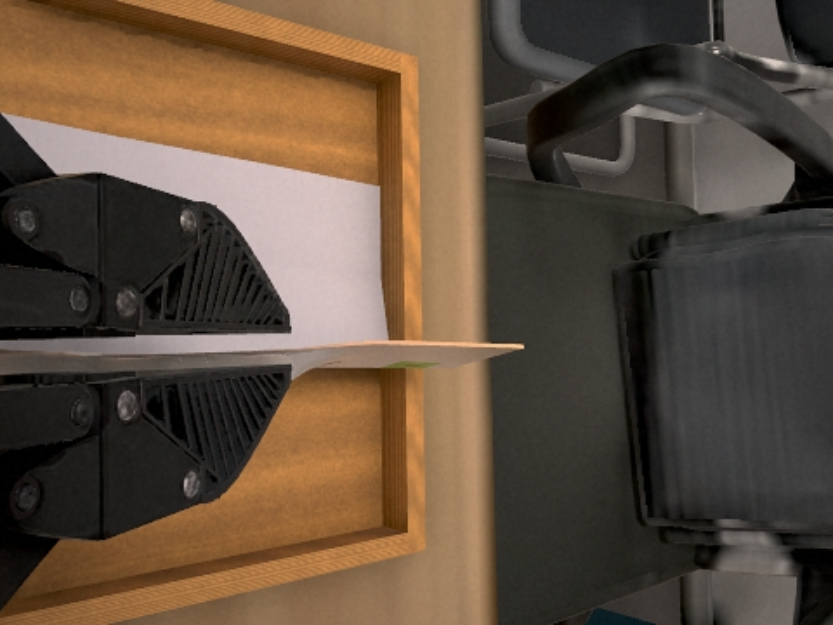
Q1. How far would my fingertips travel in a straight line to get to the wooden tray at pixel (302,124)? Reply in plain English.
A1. 139 mm from the fingertips.

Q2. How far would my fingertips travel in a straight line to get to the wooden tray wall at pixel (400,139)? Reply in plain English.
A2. 145 mm from the fingertips.

